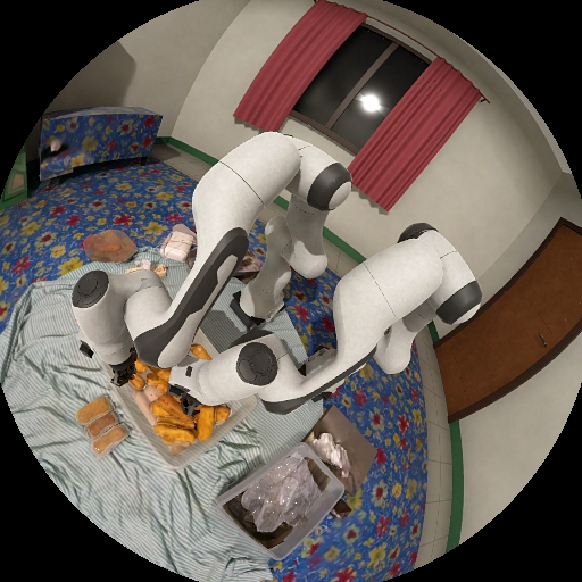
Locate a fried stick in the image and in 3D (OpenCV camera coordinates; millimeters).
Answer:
[189,435], at (-278, 396, 431)

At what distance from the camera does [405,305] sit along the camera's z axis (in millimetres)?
266

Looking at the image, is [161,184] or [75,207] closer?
[75,207]

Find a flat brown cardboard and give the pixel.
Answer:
(332, 420)

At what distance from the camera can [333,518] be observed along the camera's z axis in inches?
17.04

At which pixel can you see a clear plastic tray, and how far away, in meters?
(189,455), 0.411 meters

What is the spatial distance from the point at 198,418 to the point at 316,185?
664mm

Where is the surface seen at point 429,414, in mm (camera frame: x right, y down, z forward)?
(994, 887, 1100)

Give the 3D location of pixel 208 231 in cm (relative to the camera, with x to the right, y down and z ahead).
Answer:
(-10.7, -7.7, 25.1)

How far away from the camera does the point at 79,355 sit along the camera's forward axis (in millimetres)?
398

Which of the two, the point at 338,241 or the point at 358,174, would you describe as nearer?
the point at 358,174

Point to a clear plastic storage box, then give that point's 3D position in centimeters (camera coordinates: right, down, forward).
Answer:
[330,491], at (13.4, 68.5, 47.6)

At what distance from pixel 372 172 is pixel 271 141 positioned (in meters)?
1.656

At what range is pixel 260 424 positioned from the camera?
61.0 cm

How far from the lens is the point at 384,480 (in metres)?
0.627

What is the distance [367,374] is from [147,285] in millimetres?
1124

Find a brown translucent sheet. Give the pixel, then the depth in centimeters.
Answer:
(97, 249), 61.6 centimeters

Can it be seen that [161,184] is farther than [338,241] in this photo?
No

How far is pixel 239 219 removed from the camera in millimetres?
267

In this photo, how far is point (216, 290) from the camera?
28.4cm

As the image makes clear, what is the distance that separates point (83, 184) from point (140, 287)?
1.410m

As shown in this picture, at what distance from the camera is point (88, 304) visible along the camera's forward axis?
0.623 ft
